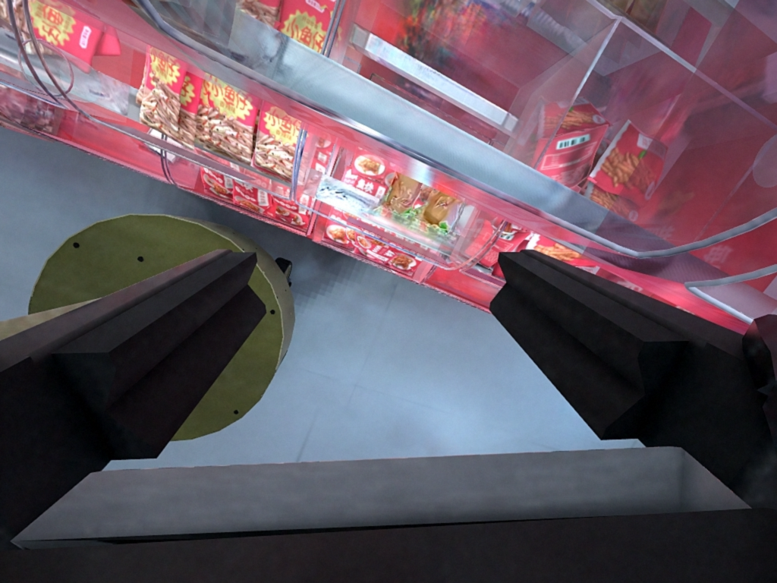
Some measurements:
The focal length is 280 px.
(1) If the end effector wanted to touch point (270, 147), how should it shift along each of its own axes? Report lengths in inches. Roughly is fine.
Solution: 6 to the left, 3 up, 13 forward
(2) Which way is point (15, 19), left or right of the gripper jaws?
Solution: left
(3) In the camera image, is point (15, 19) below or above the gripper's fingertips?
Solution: above
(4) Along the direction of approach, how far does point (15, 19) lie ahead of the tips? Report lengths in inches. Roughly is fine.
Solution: 9
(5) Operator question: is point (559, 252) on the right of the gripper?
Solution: yes
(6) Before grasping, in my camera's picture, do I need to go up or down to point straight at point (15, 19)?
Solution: up
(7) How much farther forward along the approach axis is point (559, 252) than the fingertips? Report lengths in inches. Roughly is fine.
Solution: 12
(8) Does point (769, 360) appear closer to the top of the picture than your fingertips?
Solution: no
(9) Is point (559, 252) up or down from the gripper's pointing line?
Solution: down
